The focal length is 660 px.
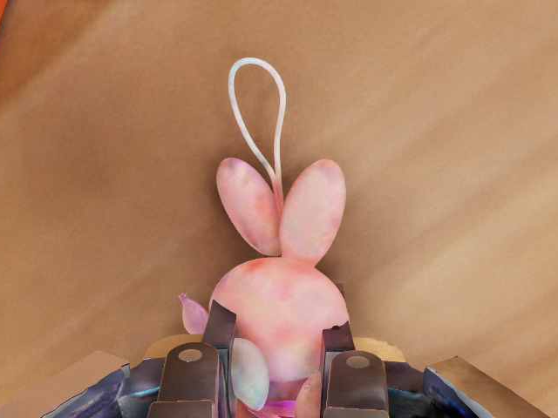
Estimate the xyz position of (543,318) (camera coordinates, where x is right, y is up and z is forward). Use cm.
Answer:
(7.6, -3.1, 18.6)

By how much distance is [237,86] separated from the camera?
16.9 centimetres

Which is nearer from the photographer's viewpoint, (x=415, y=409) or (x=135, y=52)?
(x=415, y=409)

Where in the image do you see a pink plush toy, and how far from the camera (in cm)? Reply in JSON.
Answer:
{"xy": [261, 304], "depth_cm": 15.5}

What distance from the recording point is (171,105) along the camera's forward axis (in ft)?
0.560

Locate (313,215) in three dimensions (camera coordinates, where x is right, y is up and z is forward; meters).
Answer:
(0.008, -0.002, 0.153)

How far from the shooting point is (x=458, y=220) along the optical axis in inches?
7.01

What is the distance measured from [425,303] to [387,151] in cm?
4.6

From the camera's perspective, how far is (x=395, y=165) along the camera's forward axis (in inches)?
6.84

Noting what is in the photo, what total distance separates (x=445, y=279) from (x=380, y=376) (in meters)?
0.063

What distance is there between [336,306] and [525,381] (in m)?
0.076

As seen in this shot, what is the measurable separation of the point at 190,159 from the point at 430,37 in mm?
69

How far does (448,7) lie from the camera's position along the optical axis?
0.161m

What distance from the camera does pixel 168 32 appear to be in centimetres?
16.5

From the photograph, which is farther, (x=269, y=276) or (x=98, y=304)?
(x=98, y=304)

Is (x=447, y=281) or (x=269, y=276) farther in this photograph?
(x=447, y=281)

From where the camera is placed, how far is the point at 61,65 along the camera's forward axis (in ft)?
0.552

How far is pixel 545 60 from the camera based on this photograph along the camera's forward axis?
0.164m
